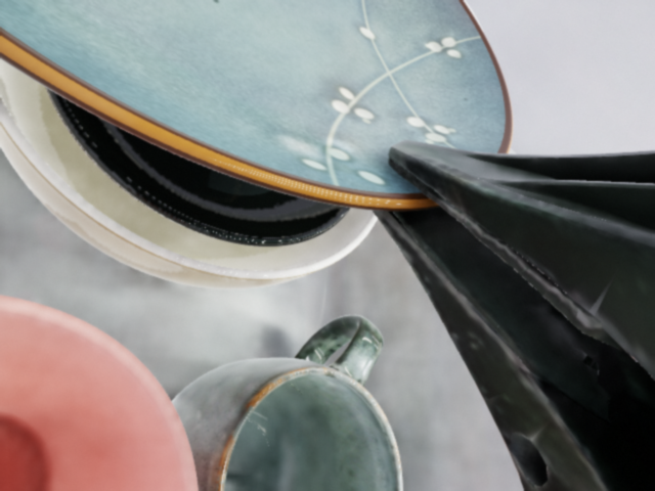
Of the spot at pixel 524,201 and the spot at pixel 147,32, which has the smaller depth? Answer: From the camera's viewpoint, the closer of the spot at pixel 524,201 and the spot at pixel 147,32 is the spot at pixel 524,201.
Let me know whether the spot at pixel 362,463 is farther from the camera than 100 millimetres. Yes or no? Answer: Yes.
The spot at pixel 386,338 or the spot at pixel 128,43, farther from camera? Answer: Out of the spot at pixel 386,338 and the spot at pixel 128,43, the one further from the camera is the spot at pixel 386,338.
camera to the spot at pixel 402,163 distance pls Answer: The distance from the camera to the spot at pixel 402,163 comes out to 106 millimetres.
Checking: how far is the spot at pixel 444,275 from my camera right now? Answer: Relative to the camera, the spot at pixel 444,275 sits at a depth of 90 millimetres.
